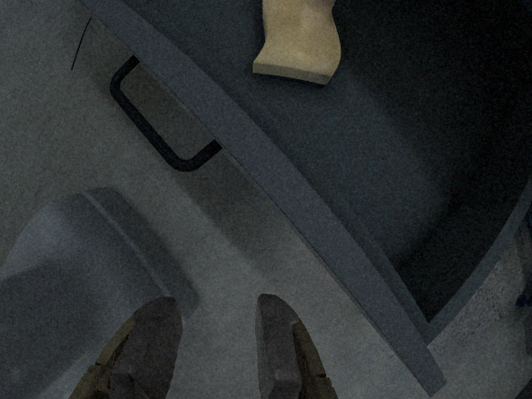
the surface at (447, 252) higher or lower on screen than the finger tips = higher
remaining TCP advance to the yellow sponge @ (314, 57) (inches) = 6.3
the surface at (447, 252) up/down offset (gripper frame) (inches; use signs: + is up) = -1.3
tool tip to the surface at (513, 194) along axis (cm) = 6.1
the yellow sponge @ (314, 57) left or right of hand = right
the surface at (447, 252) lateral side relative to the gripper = right
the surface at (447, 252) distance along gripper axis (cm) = 6.9
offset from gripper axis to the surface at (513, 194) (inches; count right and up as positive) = +10.5, +1.4
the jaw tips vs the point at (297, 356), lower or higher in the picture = higher
